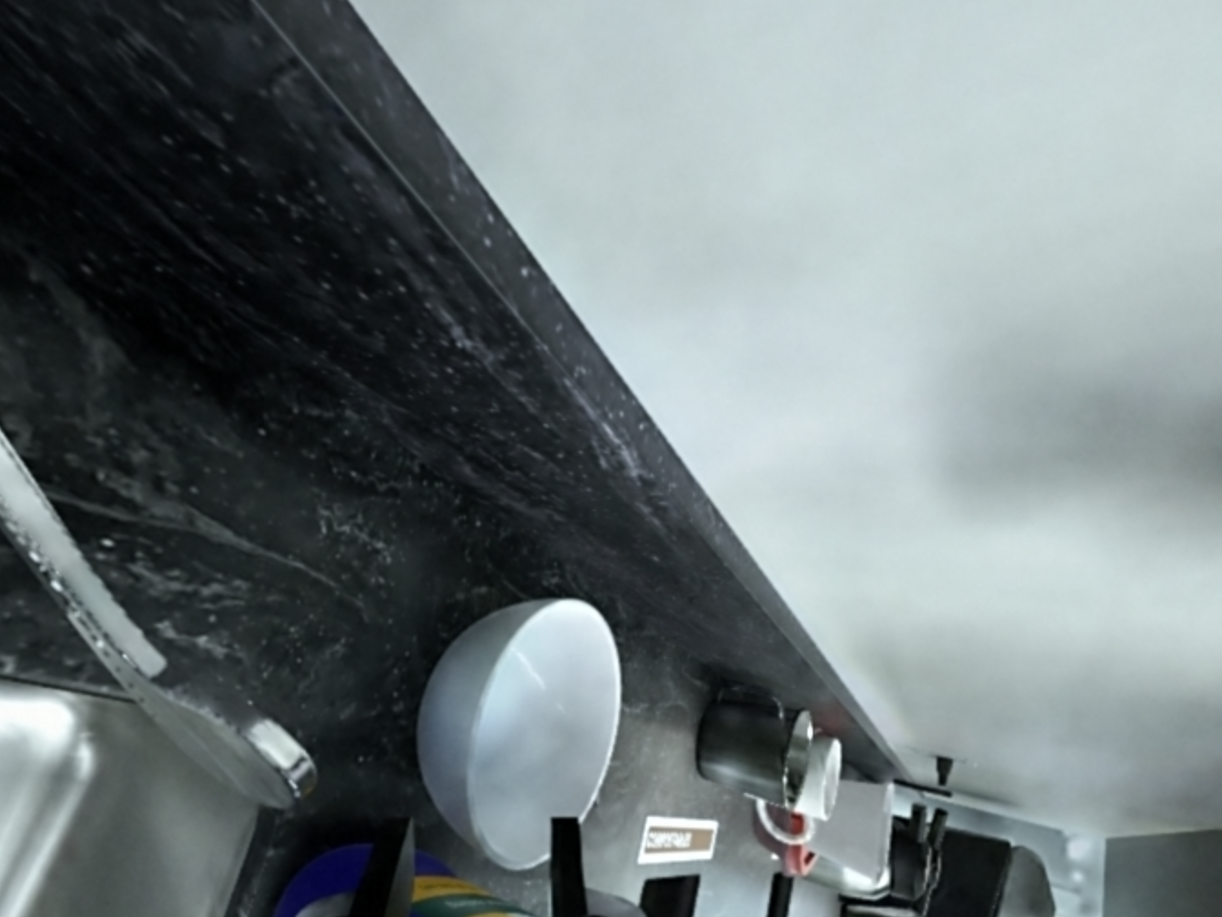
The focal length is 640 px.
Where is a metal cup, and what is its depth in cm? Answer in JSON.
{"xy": [768, 750], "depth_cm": 53.1}
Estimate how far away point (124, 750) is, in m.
0.295
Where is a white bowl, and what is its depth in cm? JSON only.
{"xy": [510, 703], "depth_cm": 33.0}
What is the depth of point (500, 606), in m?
0.330
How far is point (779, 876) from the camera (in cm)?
96.5
